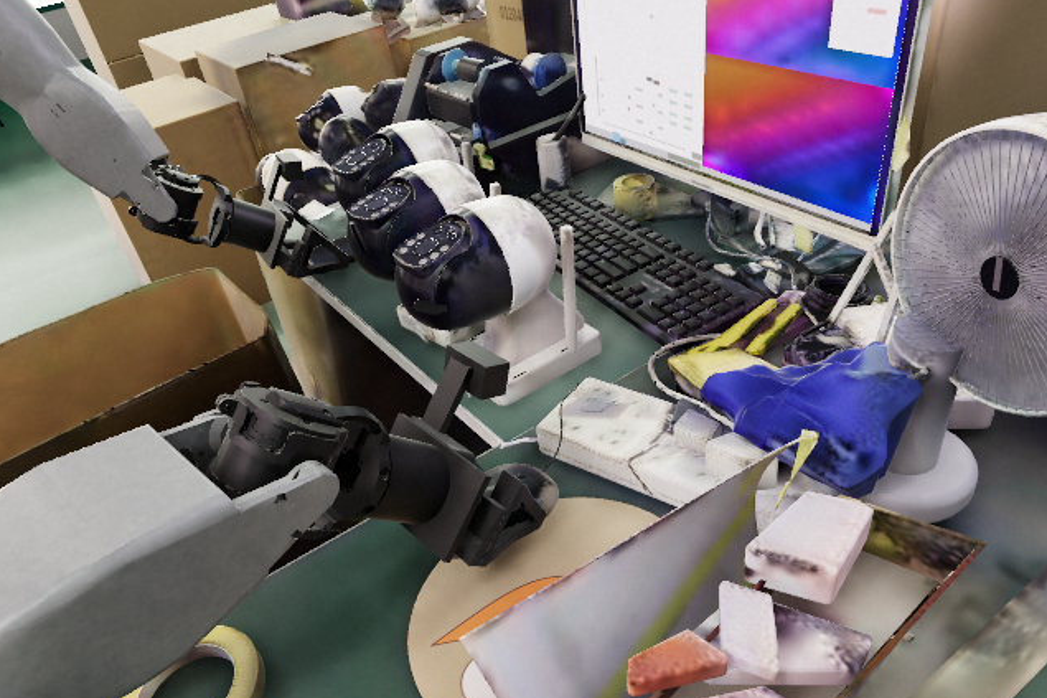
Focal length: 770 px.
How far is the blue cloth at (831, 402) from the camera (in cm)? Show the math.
True size ≈ 11.7 cm
Opposite edges: (756, 364), (901, 437)
Apparent size = √((901 - 756)² + (437 - 364)²) = 162 px
Distance = focal length · true size / apparent size = 770 · 11.7 / 162 = 55.6 cm
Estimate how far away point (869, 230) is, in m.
0.72
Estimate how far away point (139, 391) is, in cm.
144.3
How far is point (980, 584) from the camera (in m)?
0.53
